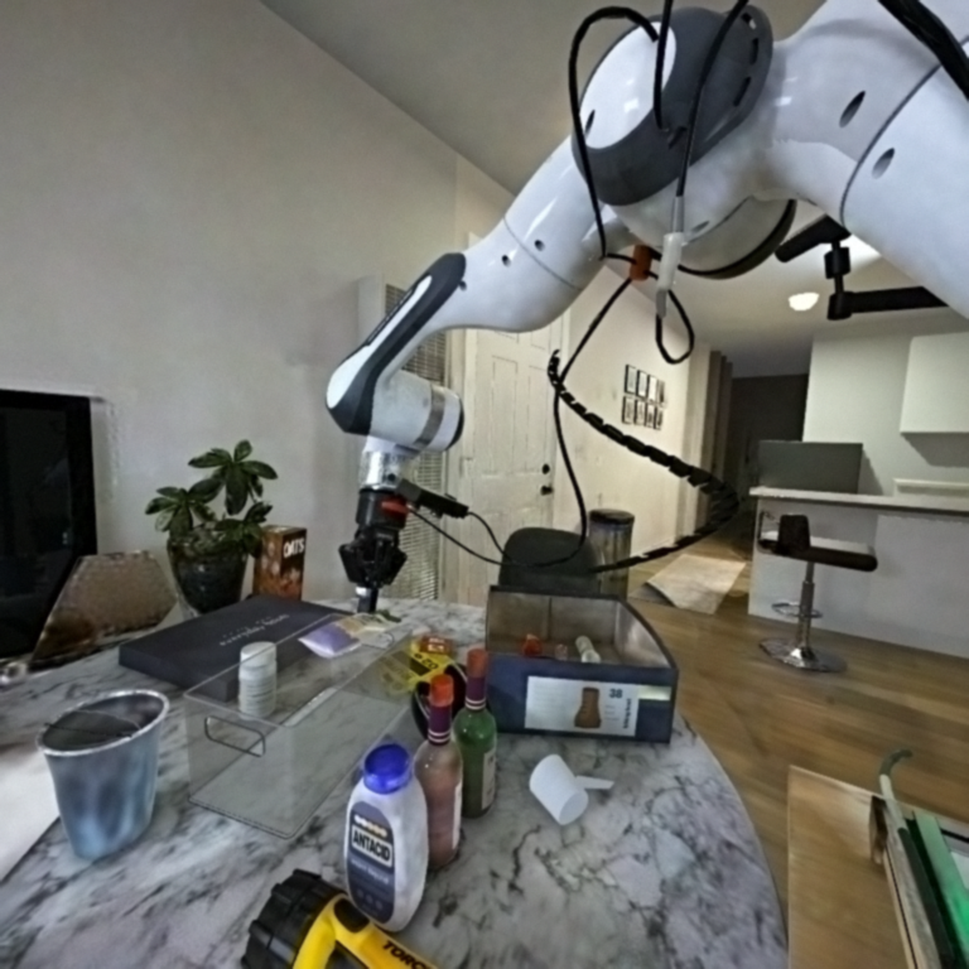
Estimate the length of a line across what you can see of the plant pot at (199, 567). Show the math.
Actual size: about 34.3 cm
Opposite edges: (197, 455), (242, 584)
Size in pixels = sqrt((242 - 197)^2 + (584 - 455)^2) = 137 px
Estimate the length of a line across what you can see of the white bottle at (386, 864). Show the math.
Actual size: about 11.7 cm
Opposite edges: (386, 793), (386, 929)
Size in pixels = 929 - 793 = 136 px
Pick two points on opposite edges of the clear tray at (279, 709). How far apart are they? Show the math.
Actual size: about 19.4 cm
Opposite edges: (239, 662), (357, 765)
Size in pixels = sqrt((357 - 239)^2 + (765 - 662)^2) = 157 px
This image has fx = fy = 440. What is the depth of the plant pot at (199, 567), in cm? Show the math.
Distance from the camera = focal length * actual size / size in pixels = 440 * 34.3 / 137 = 110.2 cm
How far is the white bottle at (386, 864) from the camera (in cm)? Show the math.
Distance from the camera = focal length * actual size / size in pixels = 440 * 11.7 / 136 = 37.9 cm
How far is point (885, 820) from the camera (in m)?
0.391
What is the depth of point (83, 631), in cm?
91.5
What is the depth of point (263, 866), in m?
0.417
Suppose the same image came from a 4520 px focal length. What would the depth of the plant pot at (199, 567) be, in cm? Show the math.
Distance from the camera = focal length * actual size / size in pixels = 4520 * 34.3 / 137 = 1131.6 cm
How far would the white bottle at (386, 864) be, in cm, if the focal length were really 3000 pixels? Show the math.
Distance from the camera = focal length * actual size / size in pixels = 3000 * 11.7 / 136 = 258.1 cm
